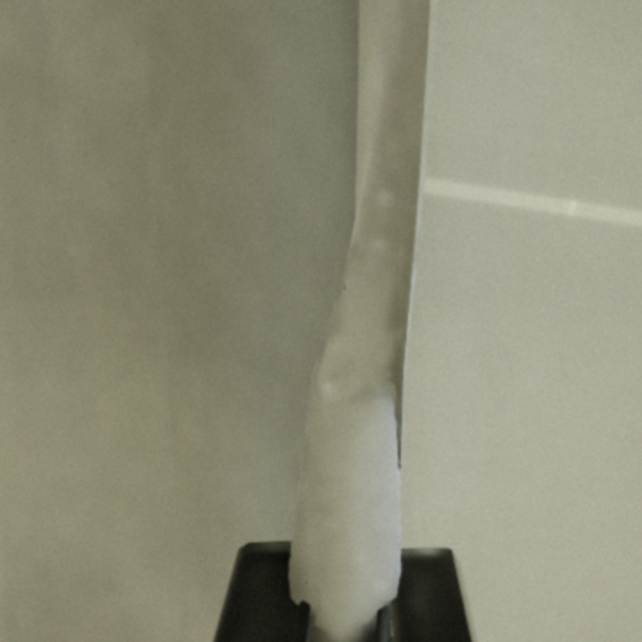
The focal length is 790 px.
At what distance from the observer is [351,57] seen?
0.153 meters

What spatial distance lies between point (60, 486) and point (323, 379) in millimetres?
137

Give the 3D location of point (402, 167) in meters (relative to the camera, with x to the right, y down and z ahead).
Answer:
(0.007, -0.012, 0.065)

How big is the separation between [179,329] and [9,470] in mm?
54

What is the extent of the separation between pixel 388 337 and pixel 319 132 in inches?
3.89

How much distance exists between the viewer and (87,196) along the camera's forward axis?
0.167 metres

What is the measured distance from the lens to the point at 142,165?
0.539ft

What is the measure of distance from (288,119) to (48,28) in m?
0.048

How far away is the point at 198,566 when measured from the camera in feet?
0.618

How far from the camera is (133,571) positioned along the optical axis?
0.191 meters

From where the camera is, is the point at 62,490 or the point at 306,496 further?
the point at 62,490

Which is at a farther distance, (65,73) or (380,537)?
(65,73)

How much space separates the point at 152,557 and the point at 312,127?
0.107m

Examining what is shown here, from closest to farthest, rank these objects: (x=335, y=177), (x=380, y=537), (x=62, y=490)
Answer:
(x=380, y=537) → (x=335, y=177) → (x=62, y=490)

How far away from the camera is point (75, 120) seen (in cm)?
16.3

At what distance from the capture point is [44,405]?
7.05 inches

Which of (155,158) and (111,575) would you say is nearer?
(155,158)

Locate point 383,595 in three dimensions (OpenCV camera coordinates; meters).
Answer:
(0.005, 0.021, 0.059)

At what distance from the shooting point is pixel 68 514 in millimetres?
187

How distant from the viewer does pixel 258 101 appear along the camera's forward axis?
0.517 ft

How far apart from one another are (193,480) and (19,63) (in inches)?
3.63

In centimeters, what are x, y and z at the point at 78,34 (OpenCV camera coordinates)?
(-4.5, -5.3, 15.9)

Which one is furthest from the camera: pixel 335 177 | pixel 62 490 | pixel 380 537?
pixel 62 490
